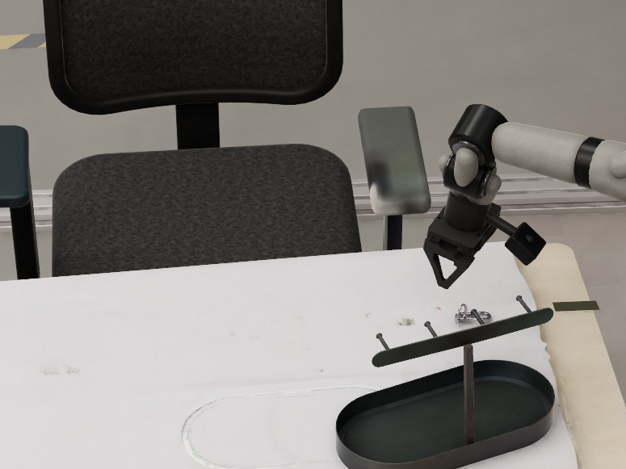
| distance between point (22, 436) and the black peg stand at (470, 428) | 0.58 m |
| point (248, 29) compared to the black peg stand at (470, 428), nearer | The black peg stand at (470, 428) |
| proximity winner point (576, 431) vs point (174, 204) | Point (576, 431) |
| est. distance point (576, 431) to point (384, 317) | 0.33 m |
